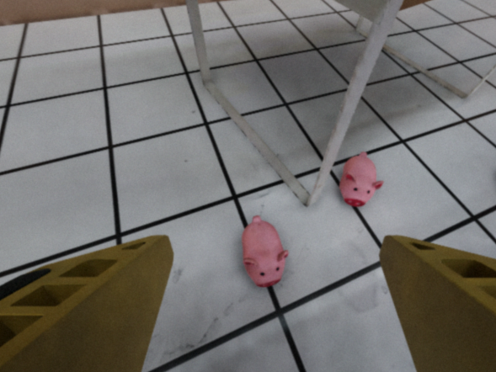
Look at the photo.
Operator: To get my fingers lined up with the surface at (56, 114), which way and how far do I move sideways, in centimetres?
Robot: 24.0 cm to the left
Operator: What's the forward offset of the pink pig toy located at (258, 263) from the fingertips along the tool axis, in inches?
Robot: 1.6 in
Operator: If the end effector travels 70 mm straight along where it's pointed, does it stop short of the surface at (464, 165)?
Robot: yes
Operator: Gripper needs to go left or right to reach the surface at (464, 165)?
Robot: right
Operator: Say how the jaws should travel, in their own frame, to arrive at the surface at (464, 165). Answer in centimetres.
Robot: 20.5 cm to the right / 4.1 cm down / 15.9 cm forward
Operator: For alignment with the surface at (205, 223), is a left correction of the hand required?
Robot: yes
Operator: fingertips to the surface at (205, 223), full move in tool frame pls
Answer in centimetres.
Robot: 5.8 cm to the left / 6.1 cm down / 8.3 cm forward
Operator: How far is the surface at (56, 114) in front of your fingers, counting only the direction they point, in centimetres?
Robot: 18.4 cm
